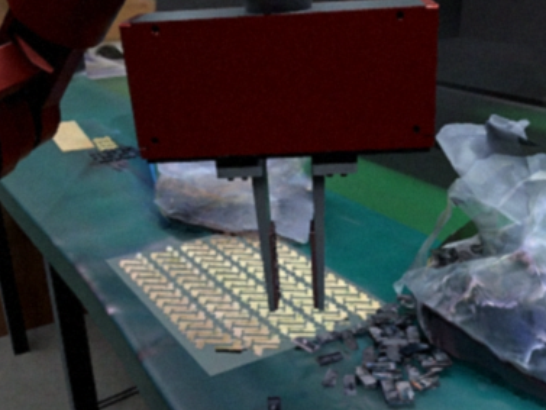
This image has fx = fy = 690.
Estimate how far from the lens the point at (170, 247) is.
28.6 inches.
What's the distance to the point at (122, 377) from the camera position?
69.8 inches.
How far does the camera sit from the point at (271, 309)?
17.0 inches.
